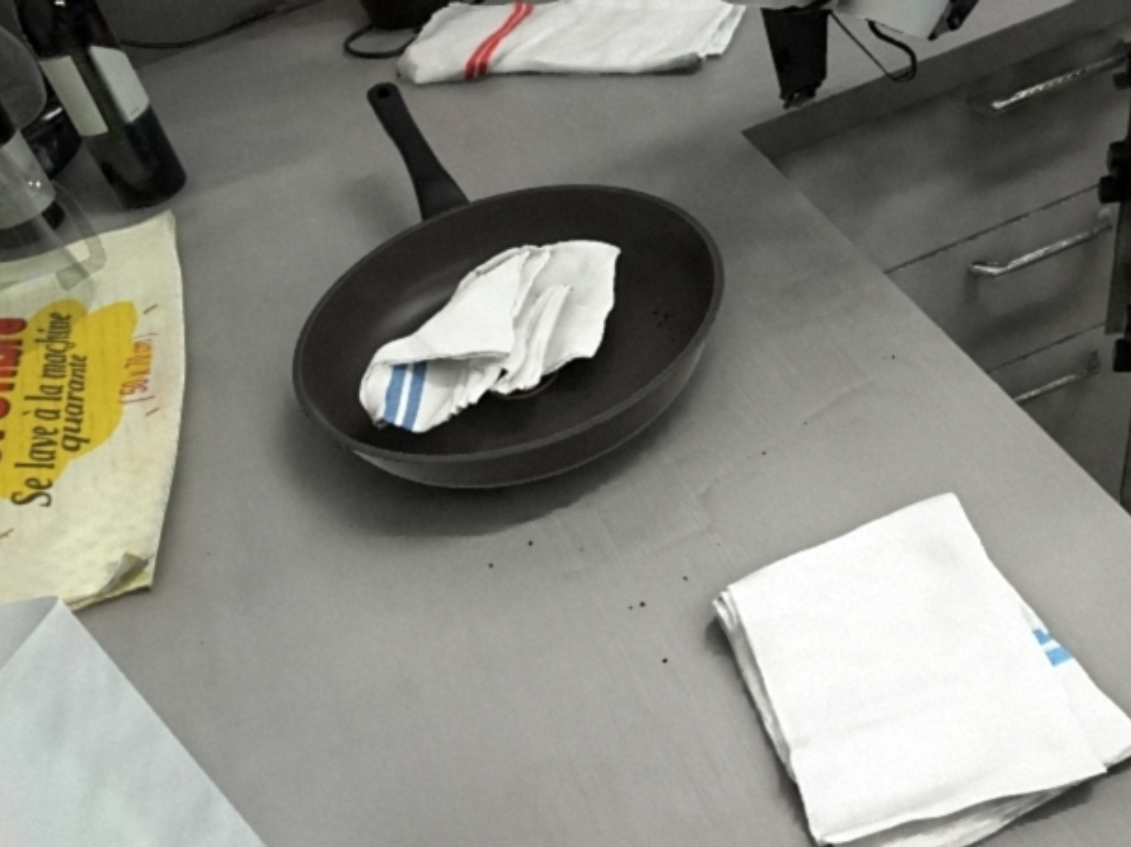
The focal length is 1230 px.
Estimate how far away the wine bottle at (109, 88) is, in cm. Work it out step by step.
Physical span ~ 7.4 cm
Endpoints: (67, 113), (135, 74)
Span in the image = sqrt((135 - 67)**2 + (113 - 74)**2) = 78 px
Depth = focal length * physical span / span in the image = 1230 * 7.4 / 78 = 116.7 cm
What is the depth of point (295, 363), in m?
0.879
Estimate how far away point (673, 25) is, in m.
1.231
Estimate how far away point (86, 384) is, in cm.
101.3
